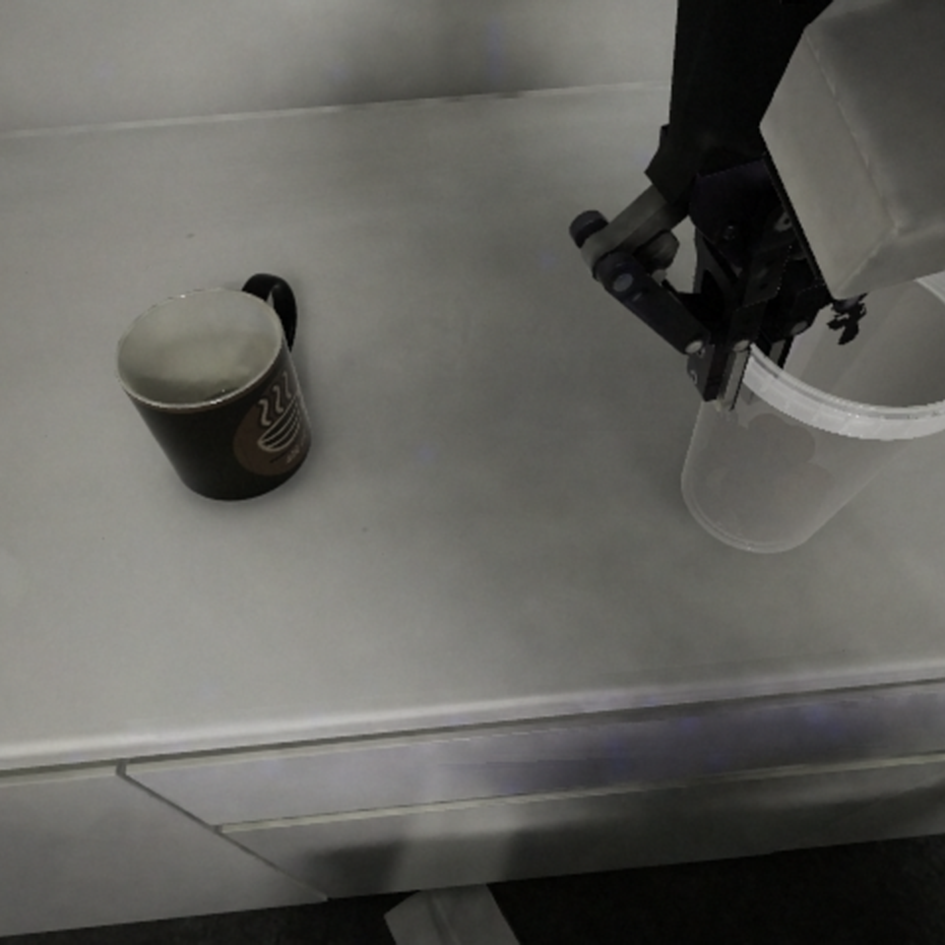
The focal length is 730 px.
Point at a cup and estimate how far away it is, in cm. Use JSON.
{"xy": [180, 357], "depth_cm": 44.0}
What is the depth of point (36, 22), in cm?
61.6
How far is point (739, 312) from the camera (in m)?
0.237
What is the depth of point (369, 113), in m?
0.693
